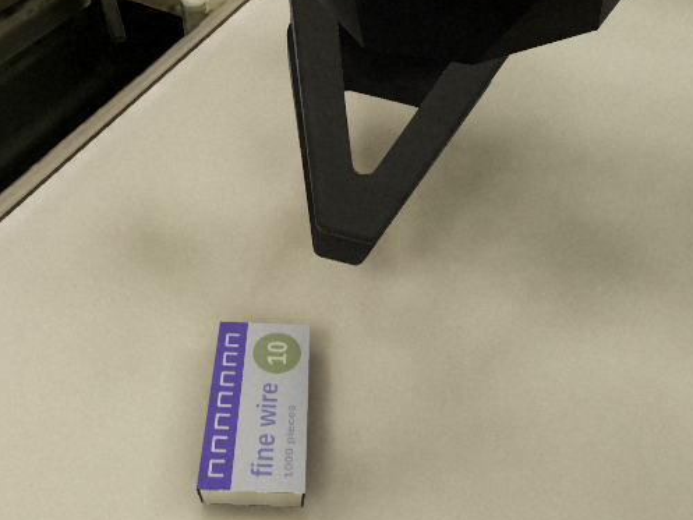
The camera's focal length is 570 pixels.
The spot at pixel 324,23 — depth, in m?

0.129

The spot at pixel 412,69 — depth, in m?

0.181

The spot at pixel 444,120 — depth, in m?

0.132

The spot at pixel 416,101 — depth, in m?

0.186

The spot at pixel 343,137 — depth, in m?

0.132

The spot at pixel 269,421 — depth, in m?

0.158

